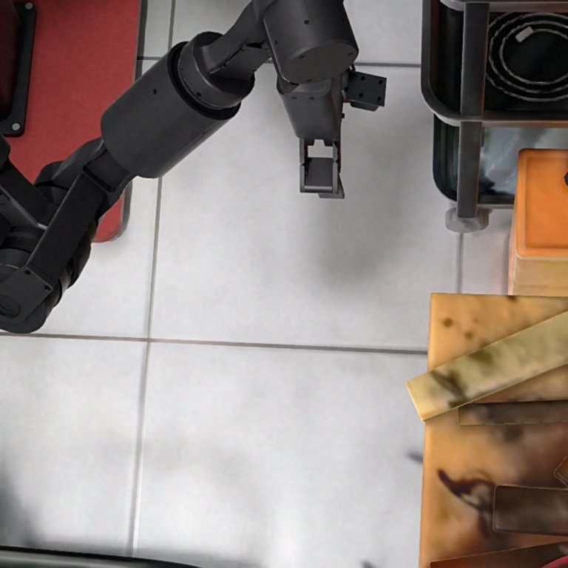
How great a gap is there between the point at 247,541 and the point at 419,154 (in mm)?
564

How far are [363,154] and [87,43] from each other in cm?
40.2

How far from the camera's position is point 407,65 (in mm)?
2617

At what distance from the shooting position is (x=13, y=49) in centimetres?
257.1

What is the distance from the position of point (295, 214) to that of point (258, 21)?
1139mm

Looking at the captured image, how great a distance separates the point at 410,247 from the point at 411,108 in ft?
0.650

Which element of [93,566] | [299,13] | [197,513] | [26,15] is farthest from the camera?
[26,15]

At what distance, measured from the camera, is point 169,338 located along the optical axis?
8.246ft

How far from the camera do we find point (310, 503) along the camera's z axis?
7.977 ft

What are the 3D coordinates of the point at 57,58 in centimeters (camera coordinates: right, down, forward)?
(-30.5, -30.4, 260.6)

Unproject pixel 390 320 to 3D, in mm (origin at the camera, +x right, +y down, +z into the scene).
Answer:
(137, 47, 2502)

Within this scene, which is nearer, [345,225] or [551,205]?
[551,205]

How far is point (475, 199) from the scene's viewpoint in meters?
2.419

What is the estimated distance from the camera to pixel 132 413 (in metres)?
2.484

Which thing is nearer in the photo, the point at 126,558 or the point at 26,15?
the point at 126,558

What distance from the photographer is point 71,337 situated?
252.2 cm

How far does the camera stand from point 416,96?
2602mm
